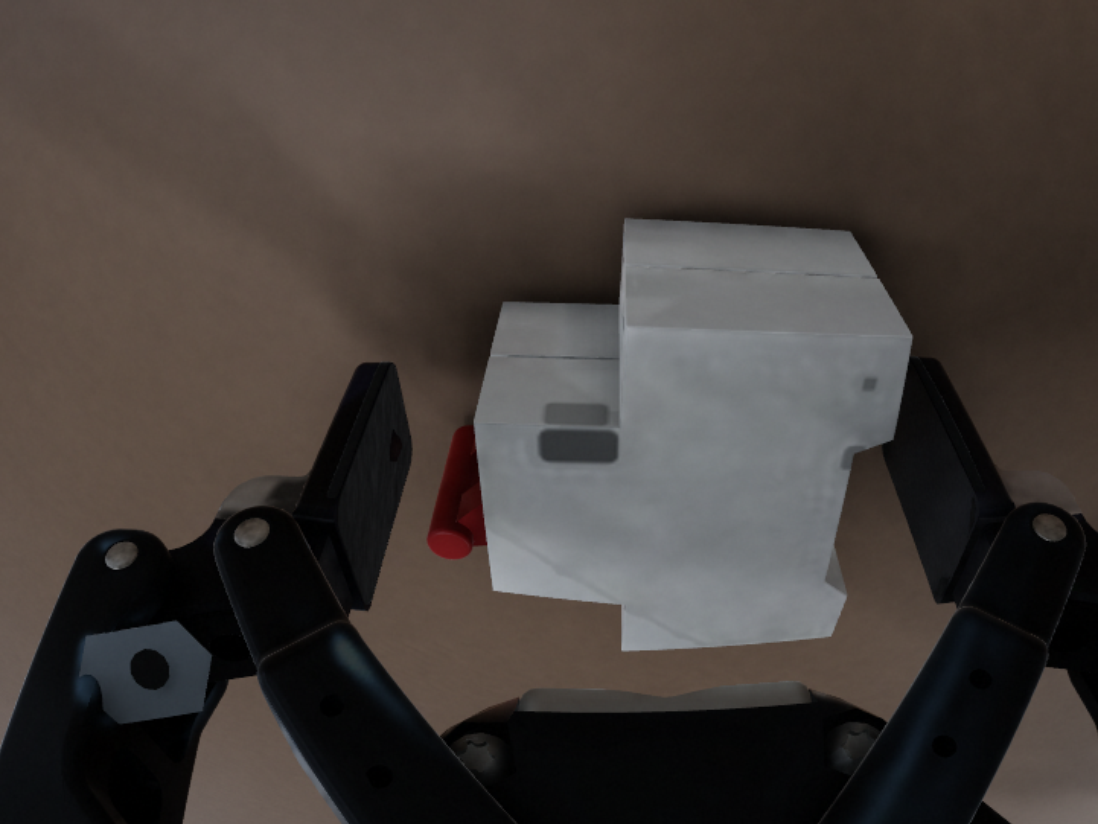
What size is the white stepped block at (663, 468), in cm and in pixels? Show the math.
Real size ≈ 7.3 cm
Endpoints: (621, 612), (736, 223)
Size in pixels = √((736 − 621)² + (612 − 223)²) = 406 px
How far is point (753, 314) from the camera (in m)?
0.107
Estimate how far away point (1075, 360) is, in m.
0.151
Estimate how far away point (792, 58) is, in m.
0.120
